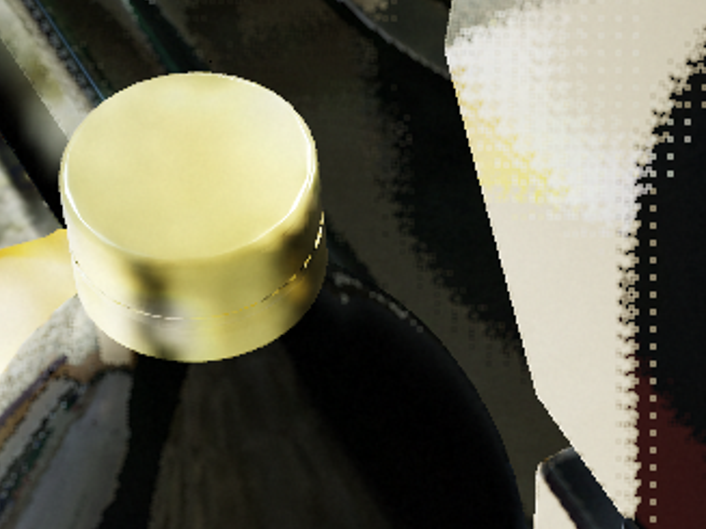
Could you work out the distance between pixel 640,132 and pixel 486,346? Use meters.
roughly 0.234 meters
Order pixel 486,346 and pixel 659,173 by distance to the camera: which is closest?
Pixel 659,173 sits closer.
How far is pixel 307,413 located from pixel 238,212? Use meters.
They're about 0.037 meters apart.
